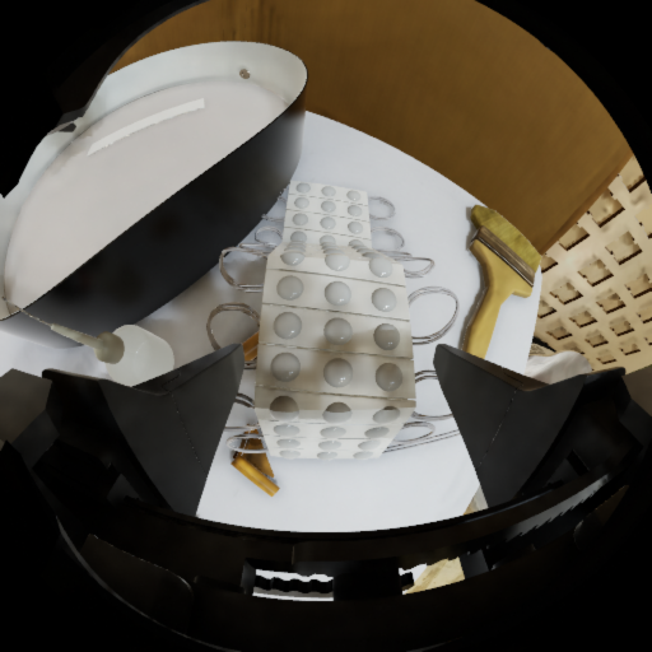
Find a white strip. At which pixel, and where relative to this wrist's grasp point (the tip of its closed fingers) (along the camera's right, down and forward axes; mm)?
(198, 105), offset (-202, -349, 152)

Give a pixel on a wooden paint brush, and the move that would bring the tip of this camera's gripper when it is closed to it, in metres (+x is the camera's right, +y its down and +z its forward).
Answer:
[490,246], offset (0.164, -0.096, 0.114)

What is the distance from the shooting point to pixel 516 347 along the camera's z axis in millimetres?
215

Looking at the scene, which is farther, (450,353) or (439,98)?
(439,98)

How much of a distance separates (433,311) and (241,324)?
159 mm

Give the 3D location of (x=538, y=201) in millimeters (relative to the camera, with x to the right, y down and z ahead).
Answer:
(346, -203, 294)

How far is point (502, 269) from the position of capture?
0.731 ft

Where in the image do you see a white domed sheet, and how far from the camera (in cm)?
(341, 315), 13.1 cm

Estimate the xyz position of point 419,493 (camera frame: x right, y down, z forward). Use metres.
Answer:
(0.074, 0.133, 0.169)

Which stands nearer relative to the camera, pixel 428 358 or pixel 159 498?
pixel 159 498

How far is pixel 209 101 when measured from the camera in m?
0.272

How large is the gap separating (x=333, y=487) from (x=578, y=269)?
712 millimetres

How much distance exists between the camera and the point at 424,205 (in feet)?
0.811

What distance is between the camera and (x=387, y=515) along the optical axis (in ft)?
0.532

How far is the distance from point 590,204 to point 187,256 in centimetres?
54.6

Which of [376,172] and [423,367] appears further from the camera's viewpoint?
[376,172]

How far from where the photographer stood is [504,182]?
1.006 feet

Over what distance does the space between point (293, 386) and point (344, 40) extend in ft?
1.496

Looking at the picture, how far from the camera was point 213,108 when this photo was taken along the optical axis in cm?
26.5

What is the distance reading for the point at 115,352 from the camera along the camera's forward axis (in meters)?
0.115
